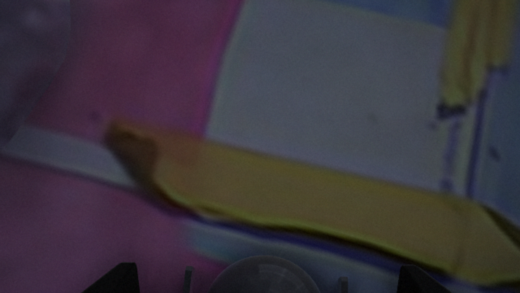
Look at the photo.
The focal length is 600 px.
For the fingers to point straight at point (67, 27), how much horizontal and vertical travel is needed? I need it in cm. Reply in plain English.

Needs 3.8 cm to the left and 4.5 cm up to point at point (67, 27).

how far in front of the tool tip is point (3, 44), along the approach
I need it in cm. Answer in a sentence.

That'd be 0.8 cm.

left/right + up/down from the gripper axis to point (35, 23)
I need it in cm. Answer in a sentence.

Aligning the claw with point (35, 23) in the tool frame takes 4.2 cm to the left and 4.7 cm up.

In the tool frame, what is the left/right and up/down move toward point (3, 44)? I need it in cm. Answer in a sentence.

Correction is 4.5 cm to the left and 4.6 cm up.

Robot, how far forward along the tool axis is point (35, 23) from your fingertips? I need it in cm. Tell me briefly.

Approx. 1.7 cm.

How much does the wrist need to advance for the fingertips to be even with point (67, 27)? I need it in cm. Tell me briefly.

Still 2.2 cm.

